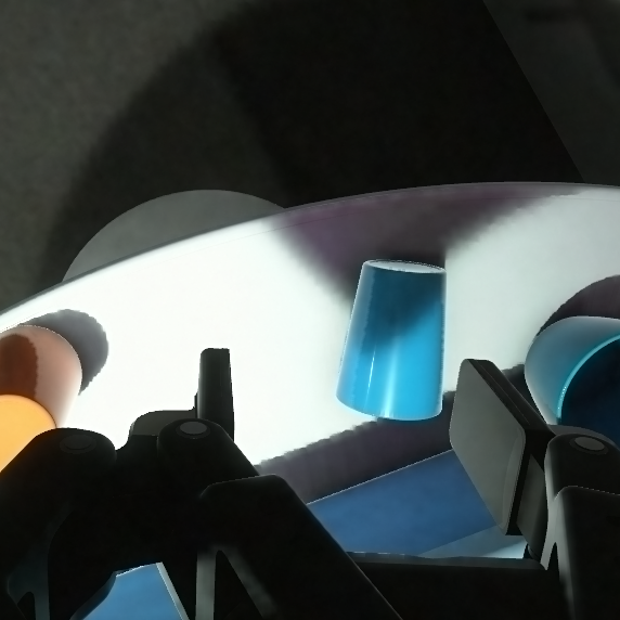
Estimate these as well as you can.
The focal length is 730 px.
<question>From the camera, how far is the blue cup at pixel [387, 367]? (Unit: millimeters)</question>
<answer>About 264 millimeters from the camera.</answer>
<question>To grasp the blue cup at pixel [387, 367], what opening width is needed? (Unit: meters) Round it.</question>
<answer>Approximately 0.03 meters.</answer>
